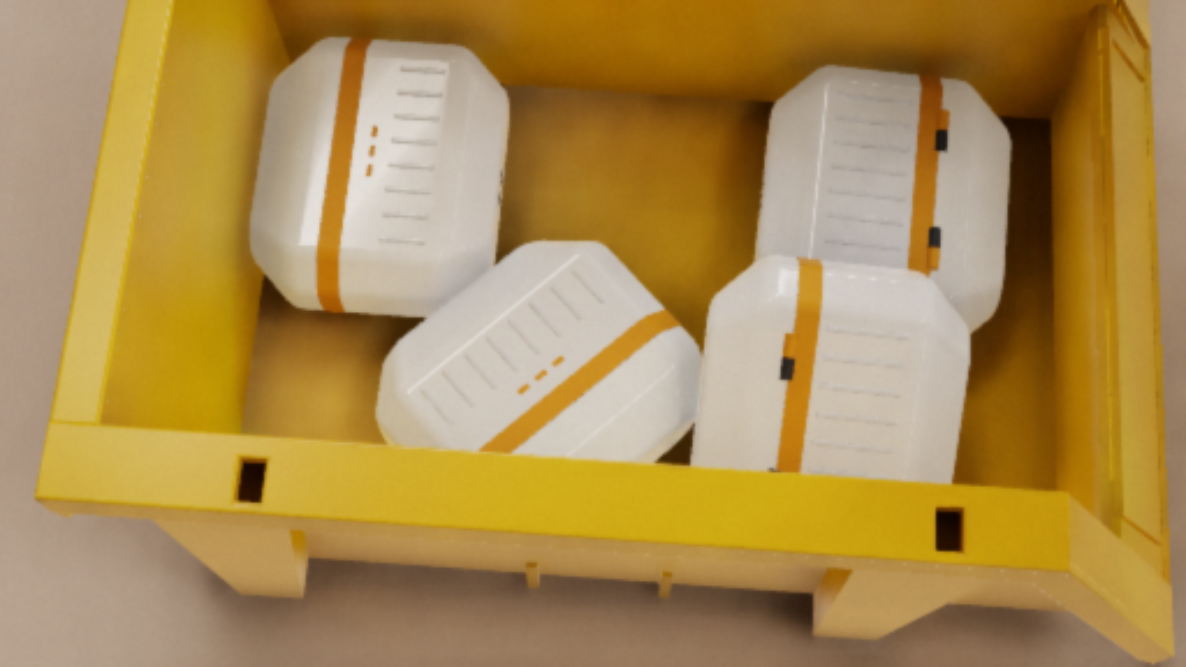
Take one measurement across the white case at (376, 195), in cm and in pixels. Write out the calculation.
Actual size: about 5.0 cm
Opposite edges: (366, 312), (391, 41)
Apparent size = sqrt((391 - 366)^2 + (312 - 41)^2) = 272 px
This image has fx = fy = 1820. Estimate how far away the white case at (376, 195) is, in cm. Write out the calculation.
Depth = focal length * actual size / apparent size = 1820 * 5.0 / 272 = 33.5 cm
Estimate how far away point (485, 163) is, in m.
0.323
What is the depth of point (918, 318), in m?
0.292
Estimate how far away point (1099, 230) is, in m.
0.295
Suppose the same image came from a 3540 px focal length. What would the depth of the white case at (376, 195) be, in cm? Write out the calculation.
Depth = focal length * actual size / apparent size = 3540 * 5.0 / 272 = 65.1 cm
